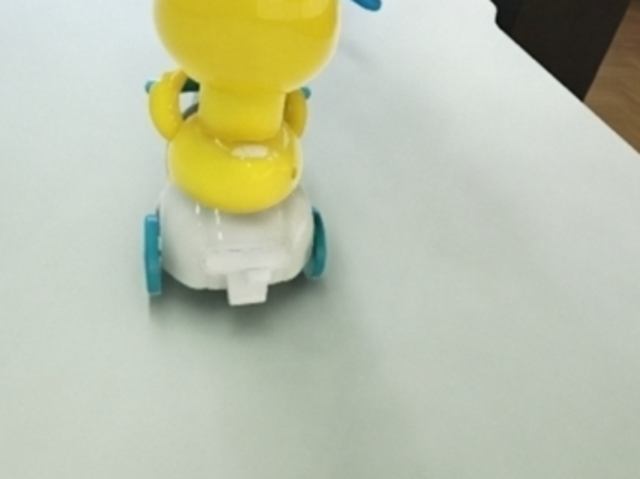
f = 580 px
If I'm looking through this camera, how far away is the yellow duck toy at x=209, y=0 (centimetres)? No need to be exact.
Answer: 13 cm.
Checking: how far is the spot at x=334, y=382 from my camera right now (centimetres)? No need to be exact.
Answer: 18 cm.
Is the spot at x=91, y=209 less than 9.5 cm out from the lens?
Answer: No.
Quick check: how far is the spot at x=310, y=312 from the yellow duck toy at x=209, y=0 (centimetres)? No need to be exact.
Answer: 11 cm.
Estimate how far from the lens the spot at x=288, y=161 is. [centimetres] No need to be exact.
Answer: 18 cm.
